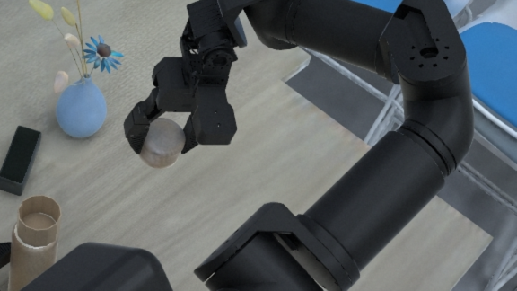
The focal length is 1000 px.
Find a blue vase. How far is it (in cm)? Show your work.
Location: (80, 101)
Edge pixels: (60, 126), (102, 93)
Size in pixels = sqrt((102 - 60)**2 + (126 - 93)**2) = 53 px
Actual size ~ 9.0 cm
Distance = focal length * actual size / size in pixels = 1000 * 9.0 / 53 = 169.8 cm
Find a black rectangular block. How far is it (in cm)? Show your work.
Location: (14, 173)
Edge pixels: (6, 155), (33, 165)
Size in pixels = sqrt((33 - 6)**2 + (165 - 155)**2) = 29 px
Actual size ~ 4.6 cm
Distance = focal length * actual size / size in pixels = 1000 * 4.6 / 29 = 158.6 cm
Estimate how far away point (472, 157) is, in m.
2.980
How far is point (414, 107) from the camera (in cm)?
109.7
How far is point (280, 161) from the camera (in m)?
1.772
